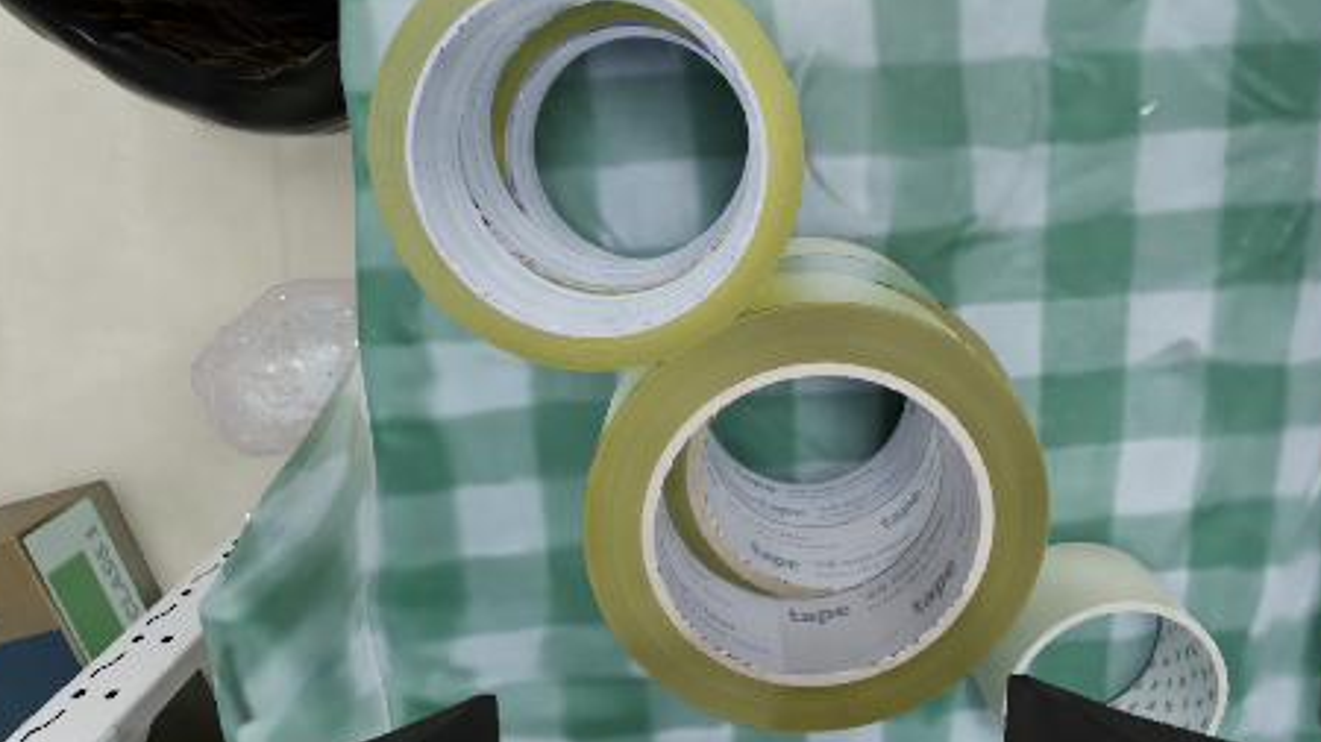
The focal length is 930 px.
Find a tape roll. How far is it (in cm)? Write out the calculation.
Pixel: (479, 4)
Opposite edges: (366, 149), (804, 149)
Apparent size = 804 - 366 = 438 px
Real size ~ 9.2 cm
Depth = focal length * real size / apparent size = 930 * 9.2 / 438 = 19.5 cm
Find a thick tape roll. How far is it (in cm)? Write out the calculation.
Pixel: (943, 611)
Opposite edges: (619, 639), (1006, 387)
Apparent size = sqrt((1006 - 619)**2 + (639 - 387)**2) = 462 px
Real size ~ 11.3 cm
Depth = focal length * real size / apparent size = 930 * 11.3 / 462 = 22.7 cm
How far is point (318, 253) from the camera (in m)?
0.75
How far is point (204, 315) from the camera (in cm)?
76.0
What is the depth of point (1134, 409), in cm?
35.3
